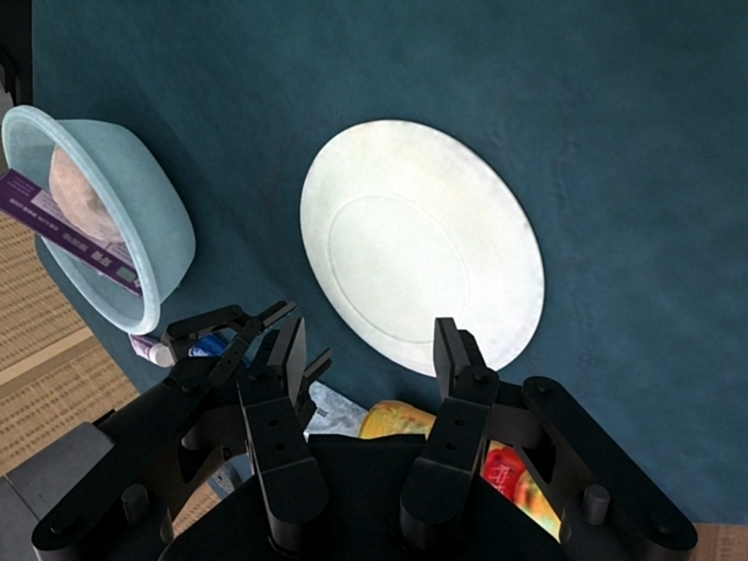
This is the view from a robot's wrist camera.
Query: how far r the fingers from point (394, 323)
Report lengths in metres. Tell me briefly.
Result: Around 0.172 m to point (394, 323).
Query: Work out how much the end effector should move sideways and vertically to point at the white round disc seen at (391, 185). Report lengths in metres. Reply in plain English.
Result: 0.013 m to the right and 0.036 m up, then it's aligned.
Query: Determine the lateral and vertical displacement of the end effector required to align it with point (703, 4) in the gripper's frame. Report lengths in metres. Tell me briefly.
Result: About 0.133 m to the right and 0.125 m up.
